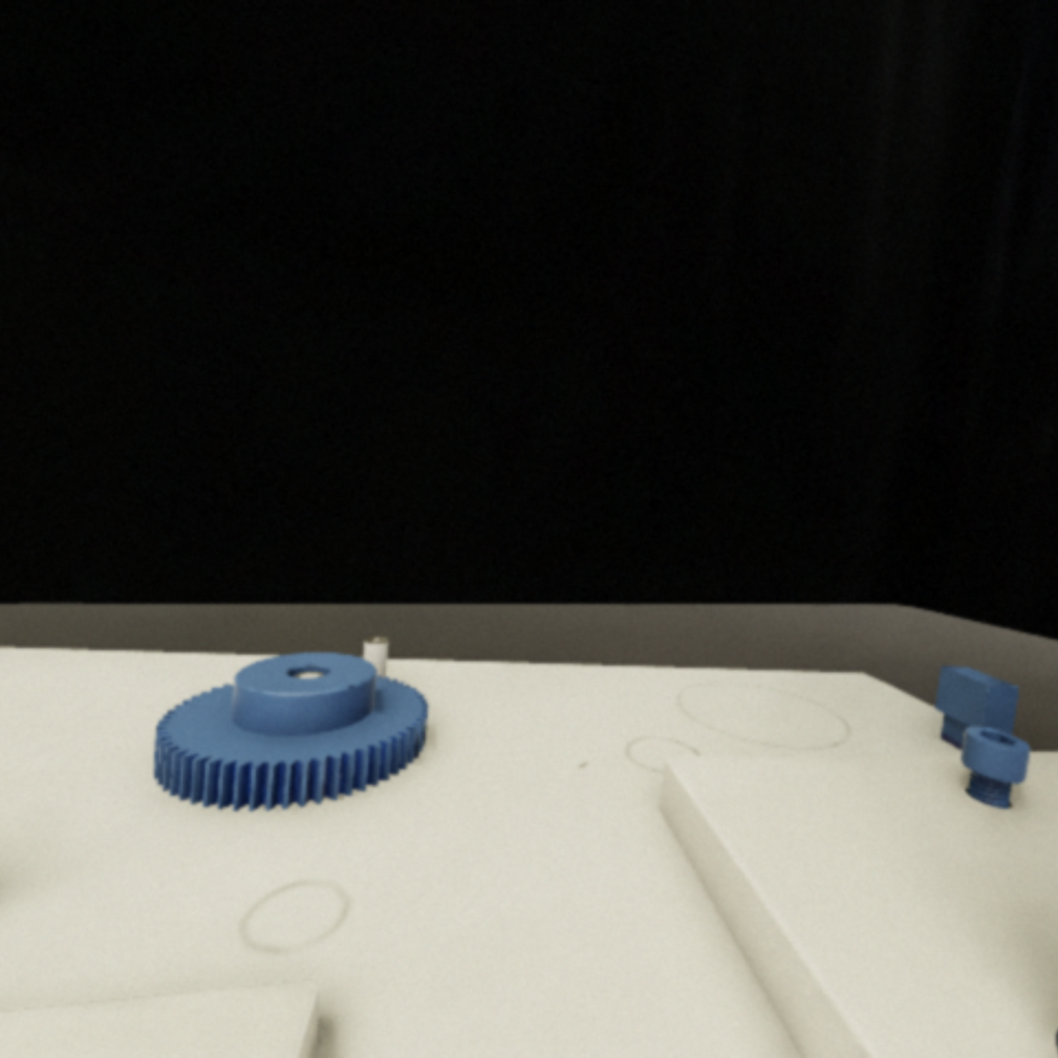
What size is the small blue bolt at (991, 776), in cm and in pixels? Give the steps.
Physical size ≈ 1.7 cm
Edges: (987, 804), (999, 731)
Apparent size = sqrt((999 - 987)^2 + (804 - 731)^2) = 74 px
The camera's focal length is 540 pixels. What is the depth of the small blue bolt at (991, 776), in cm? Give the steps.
Distance from the camera = focal length * physical size / apparent size = 540 * 1.7 / 74 = 12.4 cm
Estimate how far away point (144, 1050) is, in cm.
6.0
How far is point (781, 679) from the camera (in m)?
0.25
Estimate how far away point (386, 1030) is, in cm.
7.4
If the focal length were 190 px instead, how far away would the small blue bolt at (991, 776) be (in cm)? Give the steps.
Distance from the camera = focal length * physical size / apparent size = 190 * 1.7 / 74 = 4.4 cm
